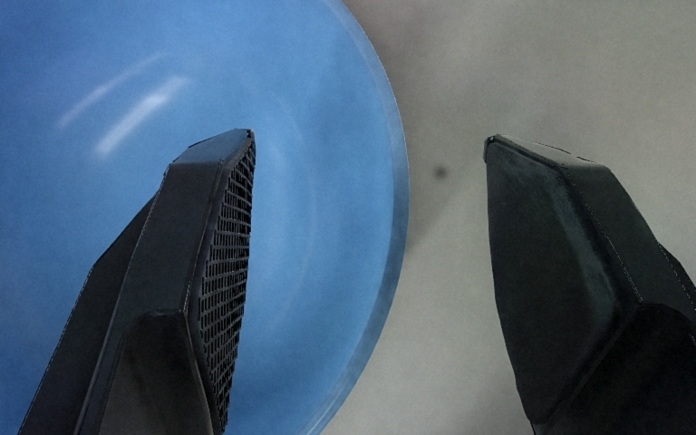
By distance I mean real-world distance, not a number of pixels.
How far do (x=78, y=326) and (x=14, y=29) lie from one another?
0.117m

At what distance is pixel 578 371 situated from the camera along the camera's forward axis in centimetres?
6.9

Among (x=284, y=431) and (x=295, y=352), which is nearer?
(x=284, y=431)

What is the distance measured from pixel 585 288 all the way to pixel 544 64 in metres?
0.112

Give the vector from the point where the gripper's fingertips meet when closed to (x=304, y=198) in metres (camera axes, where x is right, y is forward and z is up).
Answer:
(-0.015, 0.050, -0.008)

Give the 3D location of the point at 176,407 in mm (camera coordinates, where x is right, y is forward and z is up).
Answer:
(-20, 66, -22)

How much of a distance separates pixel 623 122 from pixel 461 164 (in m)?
0.046

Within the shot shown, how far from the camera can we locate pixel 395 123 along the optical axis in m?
0.106

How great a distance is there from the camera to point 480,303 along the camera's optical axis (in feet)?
0.502

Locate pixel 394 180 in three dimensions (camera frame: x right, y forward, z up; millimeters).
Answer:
(9, 104, 7)

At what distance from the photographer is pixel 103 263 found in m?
0.069

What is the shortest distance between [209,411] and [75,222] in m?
0.120

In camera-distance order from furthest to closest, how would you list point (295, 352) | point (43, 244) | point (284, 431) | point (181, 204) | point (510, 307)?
point (43, 244)
point (295, 352)
point (284, 431)
point (510, 307)
point (181, 204)

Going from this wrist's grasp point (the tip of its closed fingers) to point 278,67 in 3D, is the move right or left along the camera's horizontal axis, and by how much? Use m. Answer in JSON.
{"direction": "left", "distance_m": 0.022}

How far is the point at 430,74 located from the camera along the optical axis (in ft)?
0.552

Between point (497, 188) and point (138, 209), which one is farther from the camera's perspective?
point (138, 209)

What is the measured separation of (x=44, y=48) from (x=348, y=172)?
0.089 meters

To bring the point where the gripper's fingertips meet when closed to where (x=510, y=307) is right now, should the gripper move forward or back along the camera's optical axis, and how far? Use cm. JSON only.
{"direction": "back", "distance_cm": 1.9}

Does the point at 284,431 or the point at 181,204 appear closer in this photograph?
the point at 181,204

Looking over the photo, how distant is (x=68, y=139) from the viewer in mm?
166

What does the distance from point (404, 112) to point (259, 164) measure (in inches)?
1.79

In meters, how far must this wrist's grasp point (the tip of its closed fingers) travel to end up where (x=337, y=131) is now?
0.040

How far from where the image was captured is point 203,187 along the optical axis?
0.070 meters

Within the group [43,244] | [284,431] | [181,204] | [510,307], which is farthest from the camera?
[43,244]

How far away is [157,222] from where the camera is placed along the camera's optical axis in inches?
2.57

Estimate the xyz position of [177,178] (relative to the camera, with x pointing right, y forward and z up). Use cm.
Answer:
(-2.2, 7.2, 0.5)

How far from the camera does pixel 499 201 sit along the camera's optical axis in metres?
0.096
